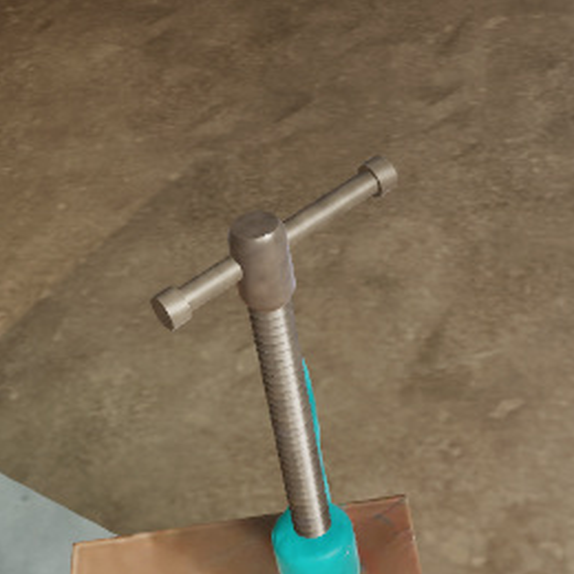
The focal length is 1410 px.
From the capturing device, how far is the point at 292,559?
1.216 feet

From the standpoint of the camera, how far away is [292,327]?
0.335 m

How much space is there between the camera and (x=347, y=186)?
13.10 inches

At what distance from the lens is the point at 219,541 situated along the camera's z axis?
1.392 ft

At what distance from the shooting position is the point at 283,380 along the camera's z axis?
0.340 m
